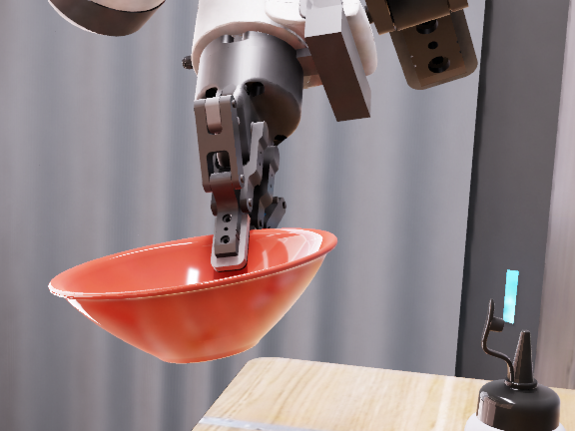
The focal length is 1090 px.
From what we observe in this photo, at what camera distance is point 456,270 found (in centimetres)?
230.7

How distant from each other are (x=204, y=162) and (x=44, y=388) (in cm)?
194.7

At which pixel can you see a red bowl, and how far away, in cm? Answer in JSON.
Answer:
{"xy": [182, 320], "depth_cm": 56.7}

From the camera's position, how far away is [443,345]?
7.705ft

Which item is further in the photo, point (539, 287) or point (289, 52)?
point (539, 287)

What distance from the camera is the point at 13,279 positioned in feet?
8.153

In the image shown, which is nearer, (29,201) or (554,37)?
(554,37)

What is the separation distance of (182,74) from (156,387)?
27.53 inches

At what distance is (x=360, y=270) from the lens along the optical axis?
2.354 metres

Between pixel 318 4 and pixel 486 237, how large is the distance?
1.640m

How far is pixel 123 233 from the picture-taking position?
95.79 inches

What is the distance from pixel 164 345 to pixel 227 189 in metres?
0.135

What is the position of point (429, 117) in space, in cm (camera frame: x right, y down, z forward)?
(29.7, -20.6, 227.7)

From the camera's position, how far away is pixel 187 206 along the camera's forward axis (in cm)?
240.9

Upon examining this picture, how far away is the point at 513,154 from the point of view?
7.527 feet

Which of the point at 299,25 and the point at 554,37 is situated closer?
the point at 299,25

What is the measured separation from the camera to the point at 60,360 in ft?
8.275

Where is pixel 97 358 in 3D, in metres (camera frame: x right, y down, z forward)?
(-0.427, 0.322, 2.471)
